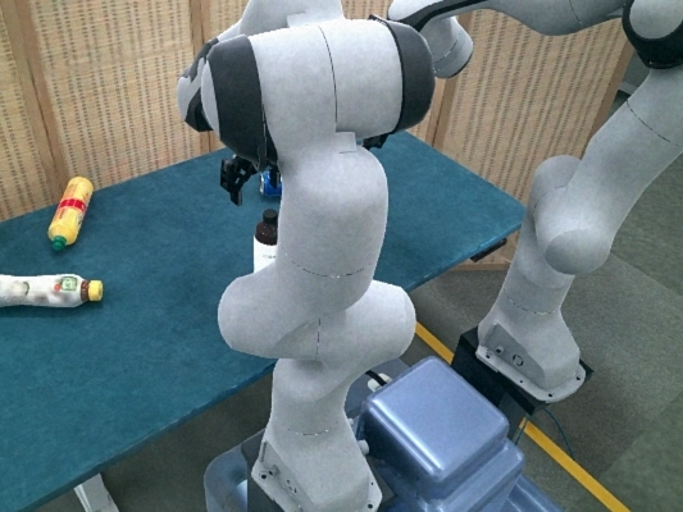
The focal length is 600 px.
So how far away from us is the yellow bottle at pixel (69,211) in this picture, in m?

1.348 m.

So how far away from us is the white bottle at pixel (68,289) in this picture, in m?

1.168 m.

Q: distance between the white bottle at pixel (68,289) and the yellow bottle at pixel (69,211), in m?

0.259 m.

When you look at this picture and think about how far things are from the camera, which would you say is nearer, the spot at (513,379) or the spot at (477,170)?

The spot at (513,379).

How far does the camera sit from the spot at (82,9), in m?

1.518 m.

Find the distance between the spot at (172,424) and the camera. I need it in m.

1.045 m.

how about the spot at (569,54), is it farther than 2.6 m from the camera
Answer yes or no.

No.

